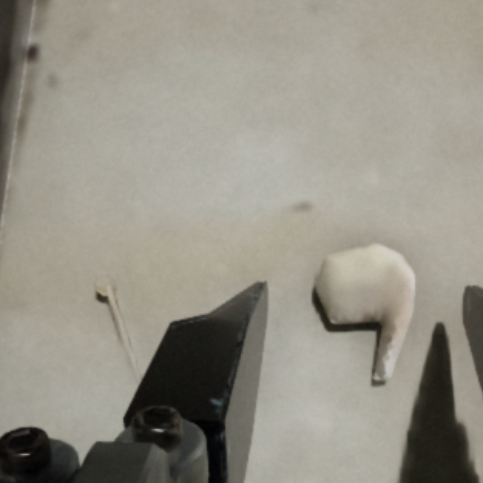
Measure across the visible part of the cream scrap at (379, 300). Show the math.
Real size ≈ 1.7 cm
Opposite edges: (350, 323), (414, 274)
Size in pixels = √((414 - 350)² + (323 - 274)²) = 81 px
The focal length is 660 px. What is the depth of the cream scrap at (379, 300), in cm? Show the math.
Depth = focal length · real size / size in pixels = 660 · 1.7 / 81 = 13.9 cm
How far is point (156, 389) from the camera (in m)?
0.08
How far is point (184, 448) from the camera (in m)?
0.07
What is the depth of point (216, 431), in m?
0.08
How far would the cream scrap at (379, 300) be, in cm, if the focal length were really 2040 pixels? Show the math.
Depth = focal length · real size / size in pixels = 2040 · 1.7 / 81 = 42.8 cm
